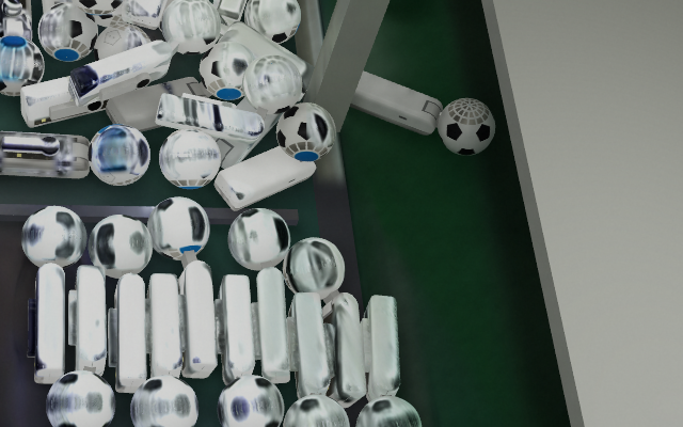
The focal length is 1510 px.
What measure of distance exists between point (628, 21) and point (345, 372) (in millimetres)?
493

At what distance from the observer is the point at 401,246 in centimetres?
162.0

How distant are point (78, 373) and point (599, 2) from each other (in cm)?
59.2

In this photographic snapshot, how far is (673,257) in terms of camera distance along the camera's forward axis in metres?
1.033

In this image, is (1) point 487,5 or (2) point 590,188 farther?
(1) point 487,5

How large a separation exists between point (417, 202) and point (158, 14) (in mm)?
346

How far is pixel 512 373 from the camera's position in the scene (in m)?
1.566

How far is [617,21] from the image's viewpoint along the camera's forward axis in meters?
1.140

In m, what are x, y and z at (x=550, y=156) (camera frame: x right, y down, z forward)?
(0.146, -0.040, 1.057)

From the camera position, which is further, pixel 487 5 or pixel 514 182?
pixel 514 182

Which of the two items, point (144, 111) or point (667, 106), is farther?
point (144, 111)

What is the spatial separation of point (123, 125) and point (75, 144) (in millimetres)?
55

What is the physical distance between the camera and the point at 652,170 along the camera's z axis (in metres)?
1.071

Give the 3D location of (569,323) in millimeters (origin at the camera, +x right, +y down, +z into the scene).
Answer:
(149, 72, 986)

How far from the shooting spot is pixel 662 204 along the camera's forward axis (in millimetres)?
1056

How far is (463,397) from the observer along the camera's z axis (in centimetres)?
153.8

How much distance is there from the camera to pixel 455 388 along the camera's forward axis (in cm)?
154.2
